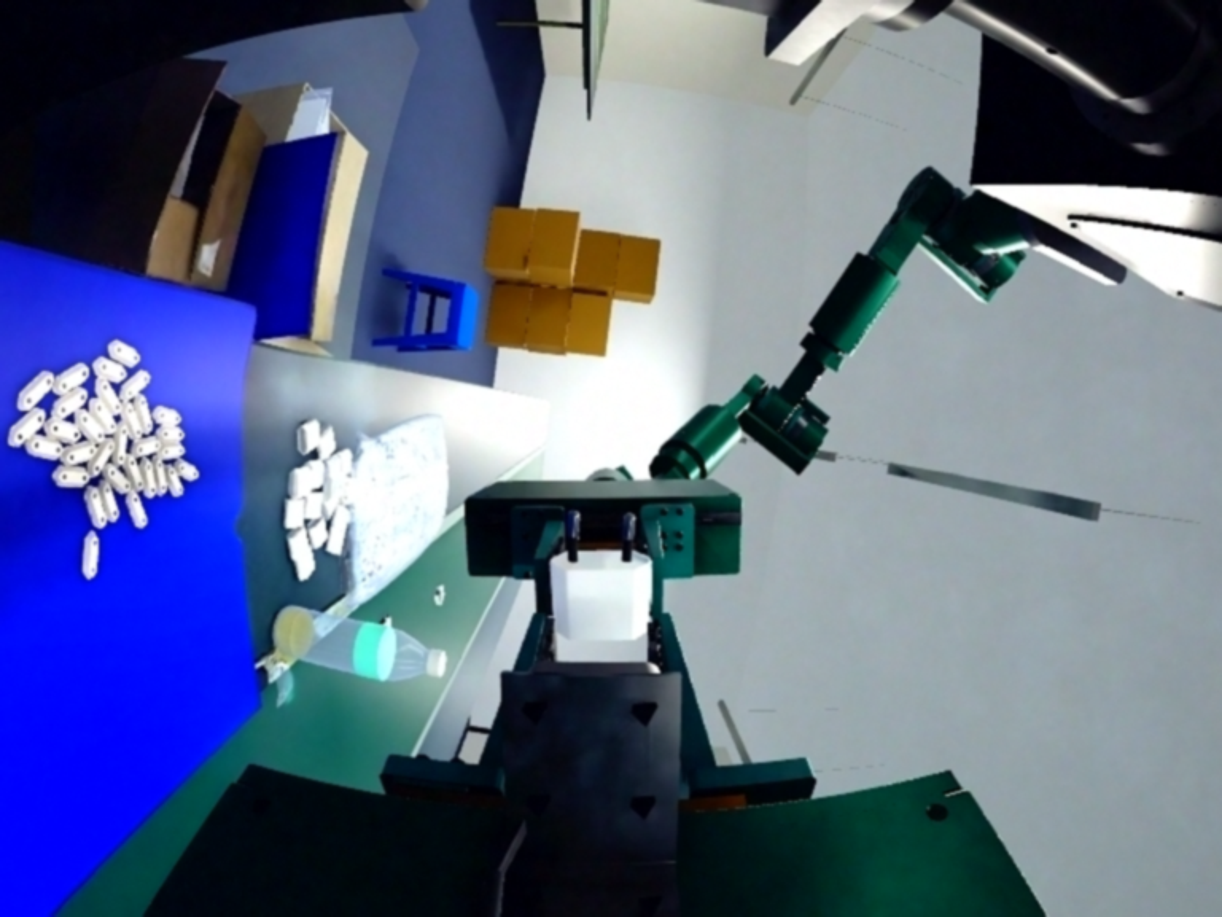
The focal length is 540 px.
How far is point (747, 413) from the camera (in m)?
0.636
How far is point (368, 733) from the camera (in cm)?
80.0
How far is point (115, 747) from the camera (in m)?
0.232
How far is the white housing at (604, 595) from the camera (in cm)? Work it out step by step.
Physical size ≈ 3.5 cm
Edges: (552, 595), (650, 595)
Apparent size = 650 − 552 = 98 px
Depth = focal length × physical size / apparent size = 540 × 3.5 / 98 = 19.3 cm
